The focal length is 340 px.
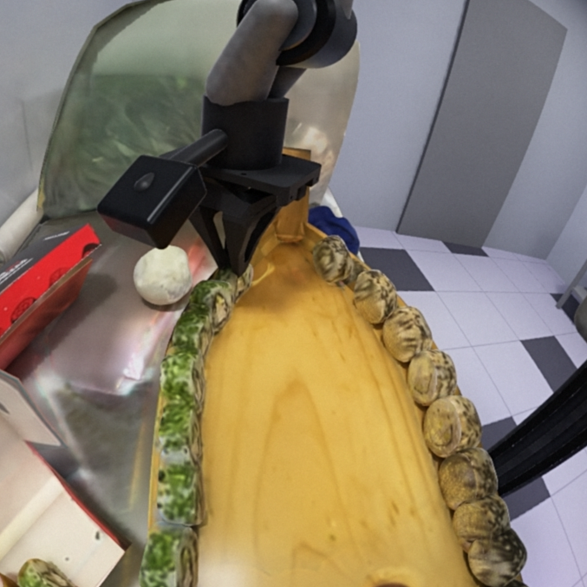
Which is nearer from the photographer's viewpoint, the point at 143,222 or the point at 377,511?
the point at 143,222

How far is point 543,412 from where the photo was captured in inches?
15.00

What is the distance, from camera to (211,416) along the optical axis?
0.682 feet

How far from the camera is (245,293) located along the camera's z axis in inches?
12.07

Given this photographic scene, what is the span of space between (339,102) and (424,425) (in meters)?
0.475

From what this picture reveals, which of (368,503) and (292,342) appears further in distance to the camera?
(292,342)

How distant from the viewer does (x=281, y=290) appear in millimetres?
317

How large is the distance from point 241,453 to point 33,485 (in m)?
0.166

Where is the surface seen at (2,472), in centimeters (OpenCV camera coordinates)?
(-19.9, 11.7, 14.2)

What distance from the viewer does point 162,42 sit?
32.9 cm

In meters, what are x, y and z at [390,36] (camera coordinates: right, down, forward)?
(0.553, -1.488, 1.486)

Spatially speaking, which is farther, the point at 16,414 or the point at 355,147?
the point at 355,147

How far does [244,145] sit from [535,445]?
1.818 feet

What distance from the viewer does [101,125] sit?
0.379 meters

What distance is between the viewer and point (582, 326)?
0.246 m

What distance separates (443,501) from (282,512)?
4.33 inches

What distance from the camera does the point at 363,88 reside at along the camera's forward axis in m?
1.701
